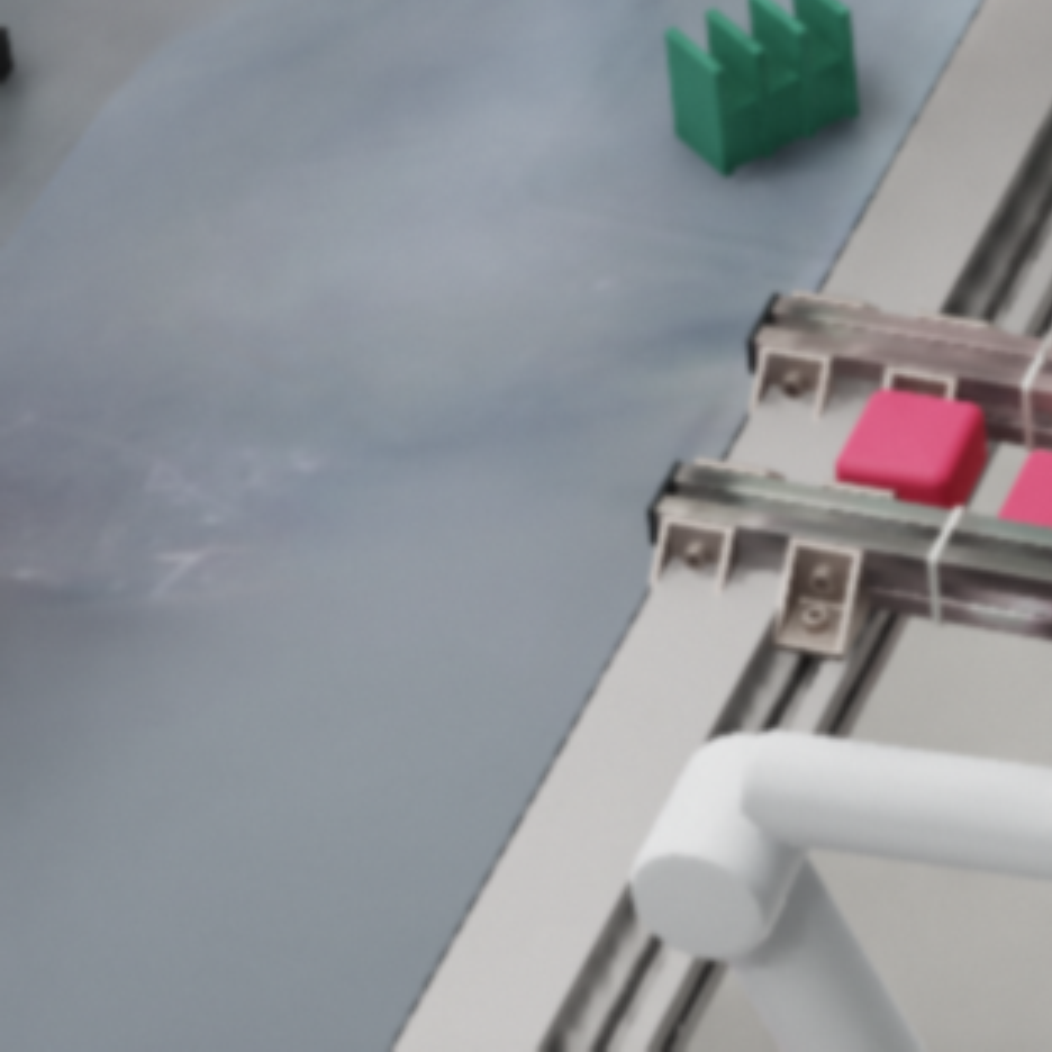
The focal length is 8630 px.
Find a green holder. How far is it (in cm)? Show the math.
Position in the image: (743, 85)
Edges: (674, 113), (852, 31)
Size in pixels = √((852 − 674)² + (113 − 31)²) = 196 px
Real size ≈ 7.7 cm
Distance = focal length × real size / size in pixels = 8630 × 7.7 / 196 = 339.0 cm
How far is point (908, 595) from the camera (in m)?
3.16
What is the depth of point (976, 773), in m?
2.59
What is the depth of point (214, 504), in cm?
321.2
